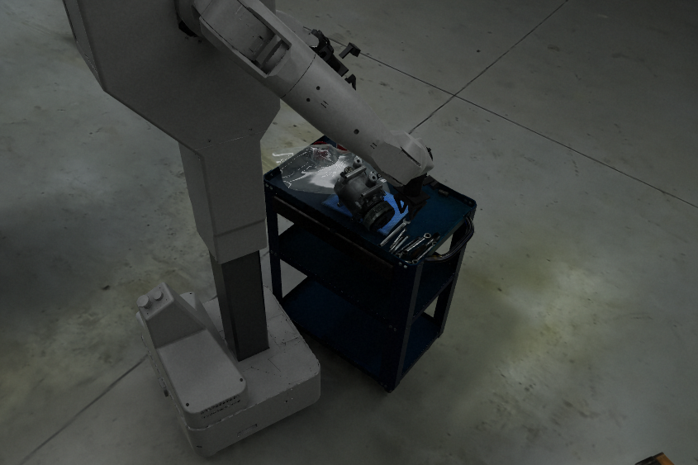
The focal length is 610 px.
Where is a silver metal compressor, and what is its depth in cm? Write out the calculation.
Pixel: (363, 187)
Opposite edges: (340, 174), (389, 220)
Apparent span = sqrt((389 - 340)^2 + (220 - 174)^2) = 67 px
Real span: about 20.9 cm
Depth = focal length * real span / apparent span = 610 * 20.9 / 67 = 190.3 cm
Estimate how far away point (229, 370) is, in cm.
199.4
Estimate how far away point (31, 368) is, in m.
2.354
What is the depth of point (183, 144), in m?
1.415
